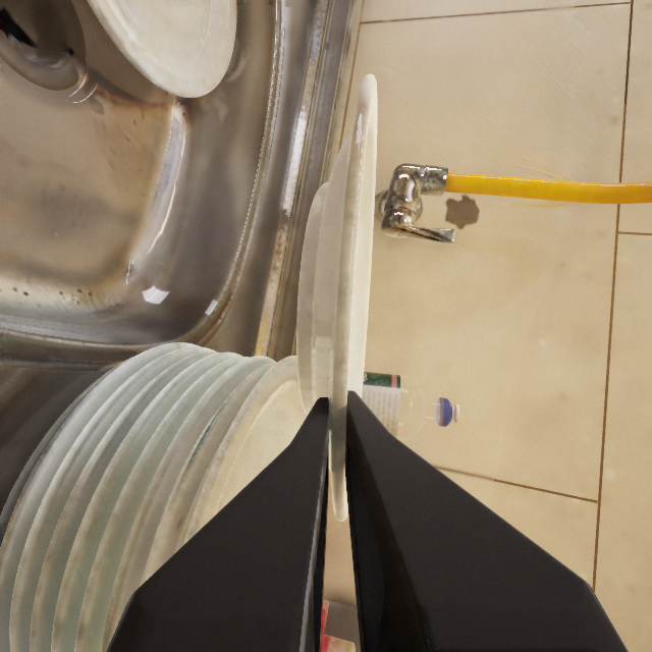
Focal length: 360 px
lens-to-white plate at pixel (352, 206) distance ... 91 millimetres
the tap lever at pixel (392, 220) to the surface at (219, 474) depth separation ... 243 millimetres
farther one between the surface at (311, 470) and the surface at (25, 451) ... the surface at (25, 451)
the surface at (249, 383) compared to the surface at (274, 246), nearer ... the surface at (249, 383)
